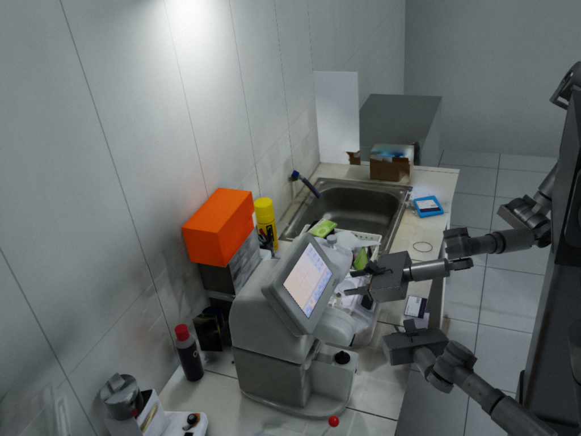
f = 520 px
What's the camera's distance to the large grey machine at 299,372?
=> 1.18 m
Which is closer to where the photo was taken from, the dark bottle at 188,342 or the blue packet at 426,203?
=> The dark bottle
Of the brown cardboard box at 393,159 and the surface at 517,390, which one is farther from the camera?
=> The brown cardboard box at 393,159
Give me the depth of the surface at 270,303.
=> 1.06 m
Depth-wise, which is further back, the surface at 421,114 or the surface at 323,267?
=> The surface at 421,114
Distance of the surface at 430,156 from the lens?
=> 2.73 m
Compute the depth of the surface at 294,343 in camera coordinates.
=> 1.13 m
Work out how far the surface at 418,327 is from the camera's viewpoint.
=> 1.47 m
